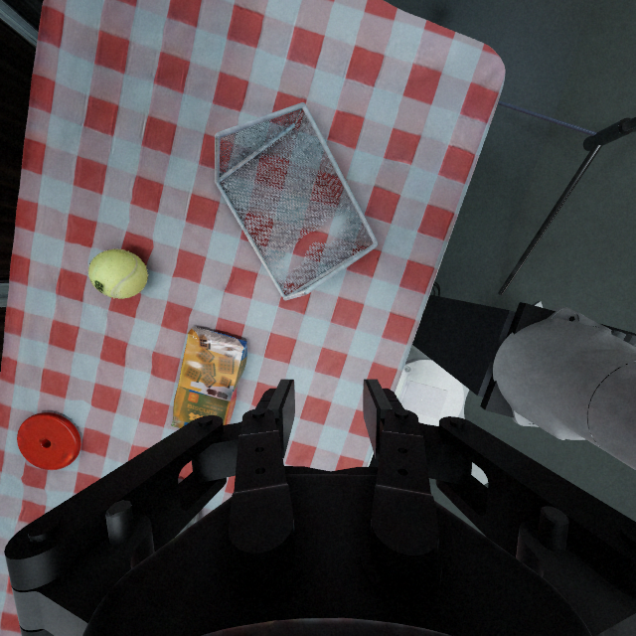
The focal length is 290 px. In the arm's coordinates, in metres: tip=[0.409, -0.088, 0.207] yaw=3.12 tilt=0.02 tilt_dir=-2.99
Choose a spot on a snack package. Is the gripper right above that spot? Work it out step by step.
Snack package: at (203, 371)
Going straight down, the gripper lands at: (323, 316)
Offset right in the image ≈ -0.178 m
Offset up in the image ≈ -0.076 m
Image right, in the arm's axes = (cos(yaw), sin(yaw)) = (cos(3.12), sin(3.12)) = (-1.000, 0.022)
Image up, in the arm's axes = (-sin(yaw), cos(yaw)) = (-0.022, -1.000)
Move = offset right * image right + offset up * image up = -0.178 * (-1.000, 0.022) + (-0.076) * (-0.022, -1.000) = (0.180, 0.072) m
New position = tip + move = (0.409, -0.088) + (0.180, 0.072) = (0.589, -0.016) m
Distance to move = sqrt(0.180^2 + 0.072^2) = 0.194 m
Lined up (within 0.02 m)? 0.194 >= 0.02, so no
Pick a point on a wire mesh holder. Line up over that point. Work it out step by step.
Wire mesh holder: at (280, 135)
Going straight down, the gripper lands at: (323, 316)
Offset right in the image ≈ -0.057 m
Offset up in the image ≈ 0.249 m
Image right, in the arm's axes = (cos(yaw), sin(yaw)) = (cos(3.12), sin(3.12)) = (-1.000, 0.022)
Image up, in the arm's axes = (-sin(yaw), cos(yaw)) = (-0.022, -1.000)
Move = offset right * image right + offset up * image up = -0.057 * (-1.000, 0.022) + 0.249 * (-0.022, -1.000) = (0.052, -0.250) m
New position = tip + move = (0.409, -0.088) + (0.052, -0.250) = (0.461, -0.338) m
Distance to move = sqrt(0.052^2 + (-0.250)^2) = 0.255 m
Lined up before moving (within 0.02 m)? 0.255 >= 0.02, so no
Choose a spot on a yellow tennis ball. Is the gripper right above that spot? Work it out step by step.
Yellow tennis ball: at (107, 268)
Going straight down, the gripper lands at: (323, 316)
Offset right in the image ≈ -0.272 m
Offset up in the image ≈ 0.073 m
Image right, in the arm's axes = (cos(yaw), sin(yaw)) = (cos(3.12), sin(3.12)) = (-1.000, 0.022)
Image up, in the arm's axes = (-sin(yaw), cos(yaw)) = (-0.022, -1.000)
Move = offset right * image right + offset up * image up = -0.272 * (-1.000, 0.022) + 0.073 * (-0.022, -1.000) = (0.270, -0.079) m
New position = tip + move = (0.409, -0.088) + (0.270, -0.079) = (0.679, -0.167) m
Distance to move = sqrt(0.270^2 + (-0.079)^2) = 0.281 m
Lined up (within 0.02 m)? 0.281 >= 0.02, so no
